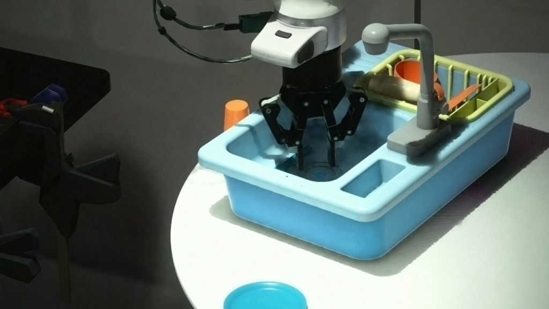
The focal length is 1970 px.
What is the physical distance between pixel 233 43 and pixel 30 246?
2.926 ft

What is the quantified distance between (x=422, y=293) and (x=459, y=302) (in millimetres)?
48

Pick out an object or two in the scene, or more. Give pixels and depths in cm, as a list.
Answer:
- yellow dish rack [473, 109]: 255.4 cm

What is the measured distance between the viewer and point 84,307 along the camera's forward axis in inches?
150.23

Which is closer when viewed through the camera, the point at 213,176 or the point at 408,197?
the point at 408,197

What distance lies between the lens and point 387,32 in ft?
7.557

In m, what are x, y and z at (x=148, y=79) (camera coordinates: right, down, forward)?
(-0.224, -0.134, 3.507)

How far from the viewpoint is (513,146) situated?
103.97 inches

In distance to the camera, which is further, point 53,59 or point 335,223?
point 53,59

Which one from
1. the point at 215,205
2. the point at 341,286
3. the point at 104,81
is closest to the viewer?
the point at 341,286

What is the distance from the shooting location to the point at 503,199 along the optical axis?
2.522 m

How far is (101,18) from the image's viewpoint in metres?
3.477

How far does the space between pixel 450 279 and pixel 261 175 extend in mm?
261

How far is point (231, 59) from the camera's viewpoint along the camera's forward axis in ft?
8.007

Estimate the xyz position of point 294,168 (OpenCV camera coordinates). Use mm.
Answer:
(25, 18, 2532)

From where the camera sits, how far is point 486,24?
10.609 feet

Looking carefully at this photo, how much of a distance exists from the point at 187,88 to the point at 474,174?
40.87 inches

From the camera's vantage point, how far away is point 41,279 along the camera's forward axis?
381.7 cm
